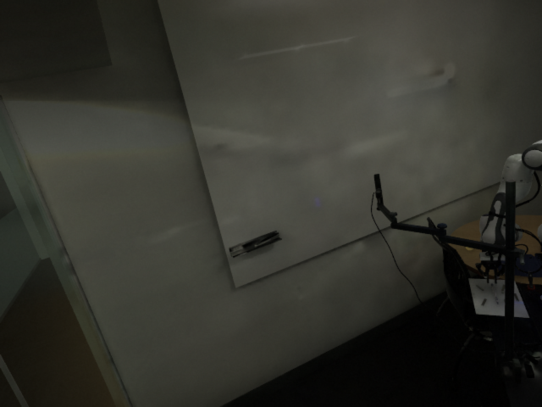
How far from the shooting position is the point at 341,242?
2.258 metres

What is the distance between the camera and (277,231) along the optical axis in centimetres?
205.4

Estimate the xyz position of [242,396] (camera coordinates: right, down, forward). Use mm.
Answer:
(-186, 1261, 2222)

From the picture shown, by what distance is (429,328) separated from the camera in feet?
8.219

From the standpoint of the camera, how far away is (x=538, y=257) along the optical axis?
192.3 cm

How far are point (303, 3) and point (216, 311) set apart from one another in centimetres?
180.7

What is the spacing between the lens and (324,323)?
237.3cm

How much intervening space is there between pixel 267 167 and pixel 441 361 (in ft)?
5.731

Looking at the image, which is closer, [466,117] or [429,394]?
[429,394]

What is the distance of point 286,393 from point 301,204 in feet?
4.228

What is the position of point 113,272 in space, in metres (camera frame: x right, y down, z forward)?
(-0.815, 0.358, 1.761)

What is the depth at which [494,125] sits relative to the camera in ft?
8.514

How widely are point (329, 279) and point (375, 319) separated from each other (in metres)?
0.577

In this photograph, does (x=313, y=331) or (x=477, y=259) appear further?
(x=313, y=331)

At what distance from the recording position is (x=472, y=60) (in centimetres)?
237.8

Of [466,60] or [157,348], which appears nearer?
[157,348]

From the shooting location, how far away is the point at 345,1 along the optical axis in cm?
192.4
